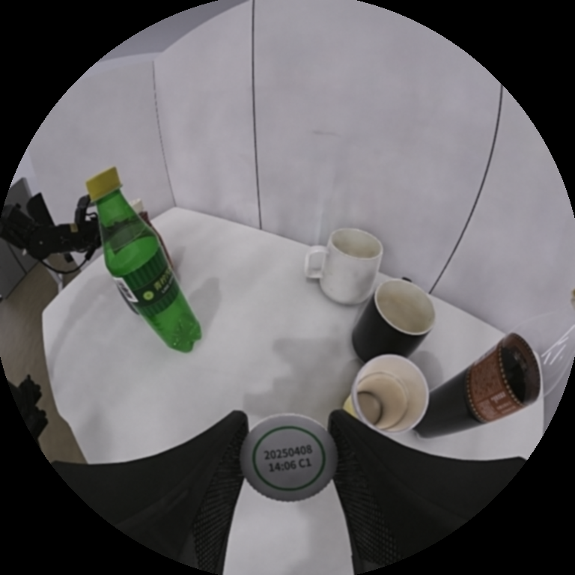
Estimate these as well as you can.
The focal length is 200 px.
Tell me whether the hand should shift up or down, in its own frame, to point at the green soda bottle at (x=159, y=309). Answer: up
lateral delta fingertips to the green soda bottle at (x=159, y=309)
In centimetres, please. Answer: 13.3 left
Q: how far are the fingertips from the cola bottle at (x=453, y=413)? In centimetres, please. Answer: 15.9
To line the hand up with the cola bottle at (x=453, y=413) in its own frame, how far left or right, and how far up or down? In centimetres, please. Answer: 14.4 right, 5.0 down
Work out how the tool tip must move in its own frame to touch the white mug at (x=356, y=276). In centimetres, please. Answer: 9.5 right, 8.8 up, 20.0 forward
